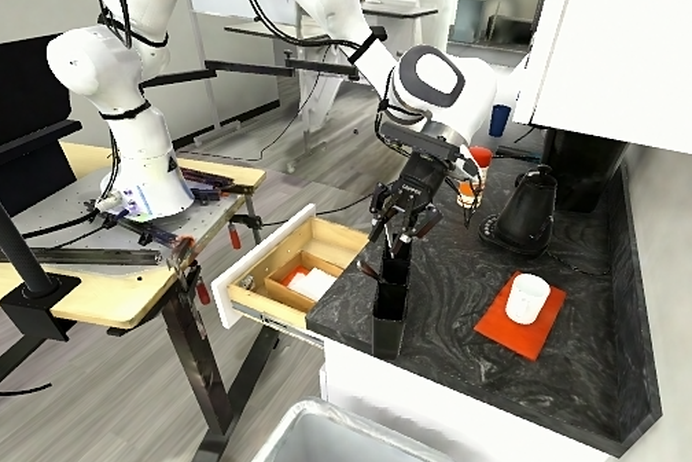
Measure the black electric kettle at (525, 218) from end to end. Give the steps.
Physical size ≈ 15.7 cm
Edges: (518, 248), (533, 187)
Size in pixels = √((533 − 518)² + (248 − 187)²) = 63 px
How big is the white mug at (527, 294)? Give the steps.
Physical size ≈ 10.5 cm
Edges: (515, 320), (537, 276)
Size in pixels = √((537 − 515)² + (320 − 276)²) = 49 px
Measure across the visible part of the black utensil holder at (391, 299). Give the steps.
Physical size ≈ 6.4 cm
Edges: (374, 296), (407, 299)
Size in pixels = √((407 − 374)² + (299 − 296)²) = 33 px
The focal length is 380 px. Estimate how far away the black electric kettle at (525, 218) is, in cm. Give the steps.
Depth = focal length × physical size ÷ size in pixels = 380 × 15.7 ÷ 63 = 94.7 cm
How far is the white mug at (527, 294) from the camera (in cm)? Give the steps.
Depth = focal length × physical size ÷ size in pixels = 380 × 10.5 ÷ 49 = 81.4 cm
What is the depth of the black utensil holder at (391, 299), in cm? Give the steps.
Depth = focal length × physical size ÷ size in pixels = 380 × 6.4 ÷ 33 = 73.7 cm
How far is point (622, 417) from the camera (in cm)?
63.7
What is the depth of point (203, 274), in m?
2.122
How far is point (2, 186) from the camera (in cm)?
90.3
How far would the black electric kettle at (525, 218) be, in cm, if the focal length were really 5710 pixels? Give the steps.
Depth = focal length × physical size ÷ size in pixels = 5710 × 15.7 ÷ 63 = 1423.0 cm
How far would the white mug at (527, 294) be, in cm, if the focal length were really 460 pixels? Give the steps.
Depth = focal length × physical size ÷ size in pixels = 460 × 10.5 ÷ 49 = 98.6 cm
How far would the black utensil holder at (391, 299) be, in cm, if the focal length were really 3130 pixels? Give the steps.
Depth = focal length × physical size ÷ size in pixels = 3130 × 6.4 ÷ 33 = 607.0 cm
